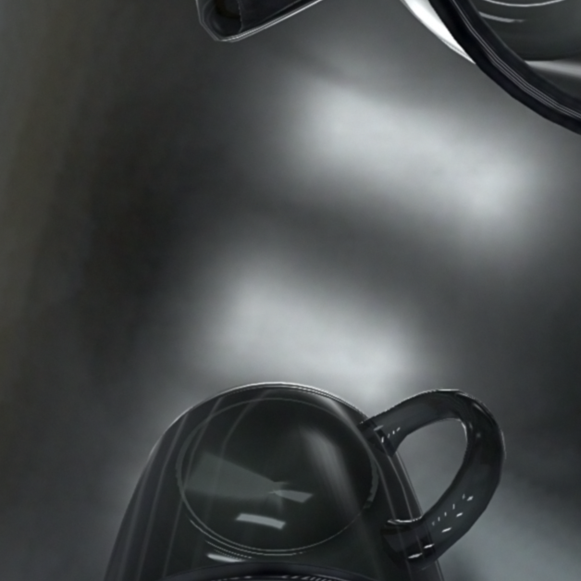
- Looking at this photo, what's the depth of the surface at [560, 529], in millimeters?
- About 134 millimeters from the camera.
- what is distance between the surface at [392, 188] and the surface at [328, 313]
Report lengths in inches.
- About 0.9 inches.
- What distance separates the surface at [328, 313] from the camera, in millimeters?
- 114 millimeters from the camera.
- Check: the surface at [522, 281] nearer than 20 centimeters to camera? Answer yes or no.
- Yes
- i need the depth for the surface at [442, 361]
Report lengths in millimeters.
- That's 118 millimeters.
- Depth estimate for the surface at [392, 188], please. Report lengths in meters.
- The camera is 0.106 meters from the surface at [392, 188].
